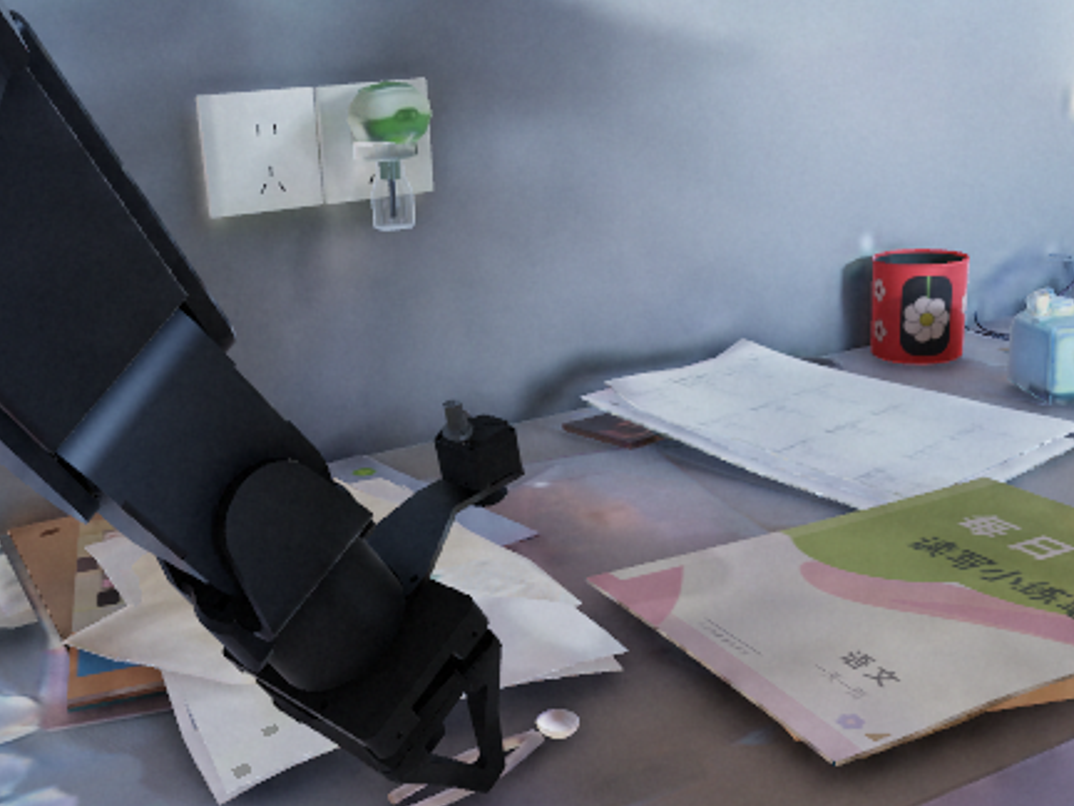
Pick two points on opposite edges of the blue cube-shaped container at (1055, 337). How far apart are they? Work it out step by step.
Real span: about 8.9 cm
Edge pixels: (1057, 404), (1067, 298)
Apparent span = sqrt((1067 - 1057)^2 + (404 - 298)^2) = 106 px
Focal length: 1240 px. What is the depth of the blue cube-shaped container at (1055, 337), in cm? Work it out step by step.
Depth = focal length * real span / apparent span = 1240 * 8.9 / 106 = 104.1 cm
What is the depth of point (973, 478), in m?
0.839
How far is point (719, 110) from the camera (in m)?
1.068
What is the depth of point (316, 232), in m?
0.929
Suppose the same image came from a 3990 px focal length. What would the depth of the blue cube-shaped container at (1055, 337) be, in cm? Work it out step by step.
Depth = focal length * real span / apparent span = 3990 * 8.9 / 106 = 335.0 cm
